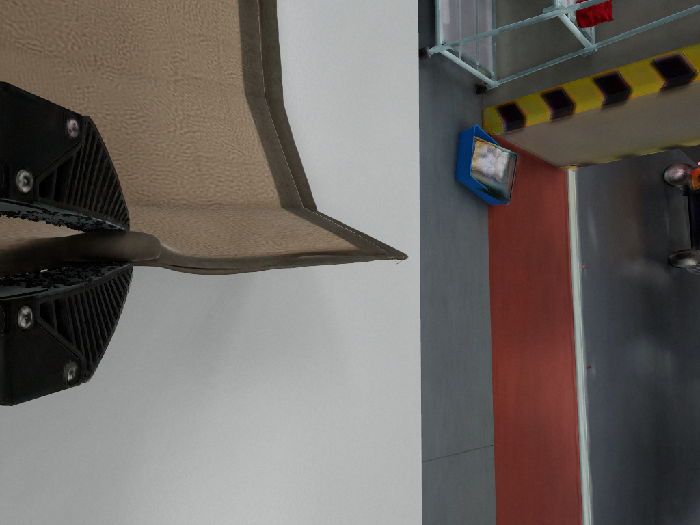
I need the depth offset of the blue bin at (467, 177) relative to pixel (141, 433), please. Tell me briefly. 1.724 meters more distance.
Could you estimate how far the rack at (477, 37) is from the camera? Tell me briefly. Looks like 1.834 meters.
depth of pixel (104, 361)
Tell me briefly. 0.309 meters, roughly.
distance from camera to pixel (392, 491)? Tell me briefly. It's roughly 0.471 meters from the lens.
Please compare pixel (476, 325) and pixel (76, 100) and say which is nearer to the camera. Tell me briefly. Pixel (76, 100), I think.
Quick check: how far is the blue bin at (467, 177) from pixel (141, 433)? Tell me briefly. roughly 1.850 meters
